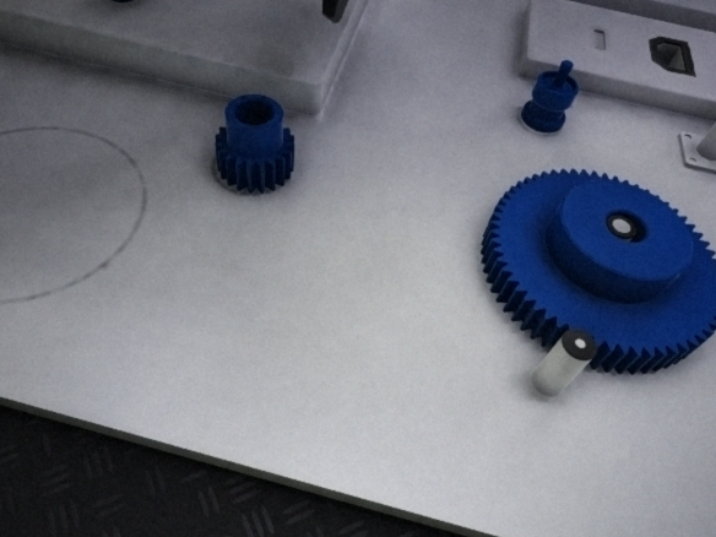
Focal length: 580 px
[request] Guess how far pixel column 110, row 348 is from the lens.
1) 0.04 meters
2) 0.02 meters
3) 0.13 meters
4) 0.07 meters
[reply] 3
[request] What depth would a depth sensor at the camera report for pixel column 500, row 271?
1) 0.24 meters
2) 0.09 meters
3) 0.15 meters
4) 0.05 meters
[reply] 3
[request] how far away is the blue stepped cylinder at pixel column 546, row 88 from the camera in this shot
1) 0.10 meters
2) 0.03 meters
3) 0.05 meters
4) 0.19 meters
[reply] 4
[request] Pixel column 692, row 120 and pixel column 86, row 327: which one is nearer to the camera?
1) pixel column 692, row 120
2) pixel column 86, row 327
[reply] 2
[request] camera distance: pixel column 674, row 95 less than pixel column 350, row 308?
1) Yes
2) No
[reply] 2
[request] How far is the blue stepped cylinder at pixel column 546, row 88 to pixel column 500, row 271?
1) 0.11 meters
2) 0.07 meters
3) 0.05 meters
[reply] 2
